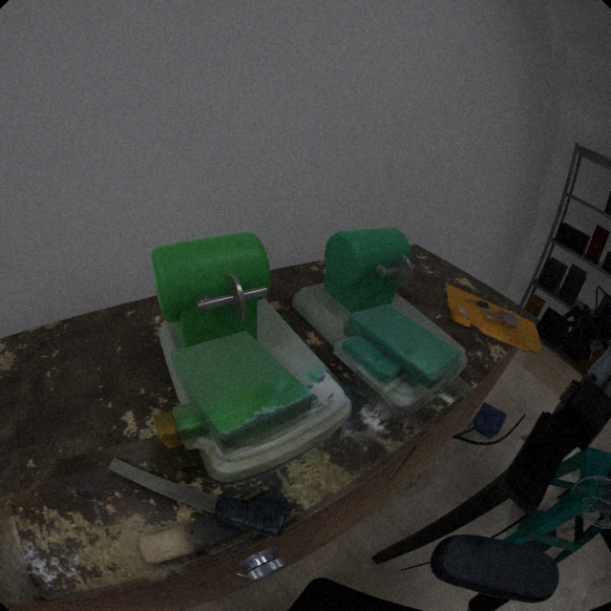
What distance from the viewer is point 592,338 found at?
439mm

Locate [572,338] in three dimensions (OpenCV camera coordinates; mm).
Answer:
(609, 75, 470)

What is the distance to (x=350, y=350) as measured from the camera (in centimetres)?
42.2

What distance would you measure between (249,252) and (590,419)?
0.532 meters

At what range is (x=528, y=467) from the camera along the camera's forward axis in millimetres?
301

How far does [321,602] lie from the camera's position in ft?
1.291

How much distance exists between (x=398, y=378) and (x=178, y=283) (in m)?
0.324

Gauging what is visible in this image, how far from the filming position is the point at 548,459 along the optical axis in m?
0.290

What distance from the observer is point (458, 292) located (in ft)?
2.511

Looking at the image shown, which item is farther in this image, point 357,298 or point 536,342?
point 536,342

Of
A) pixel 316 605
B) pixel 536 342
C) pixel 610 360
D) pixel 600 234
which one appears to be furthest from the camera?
pixel 600 234

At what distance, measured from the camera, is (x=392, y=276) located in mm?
527

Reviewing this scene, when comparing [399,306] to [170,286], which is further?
[399,306]

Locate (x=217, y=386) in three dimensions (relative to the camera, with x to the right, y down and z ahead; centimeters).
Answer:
(-9.6, 8.8, 30.1)

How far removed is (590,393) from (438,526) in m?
0.501

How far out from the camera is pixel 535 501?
0.829ft

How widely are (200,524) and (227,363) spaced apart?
194 millimetres
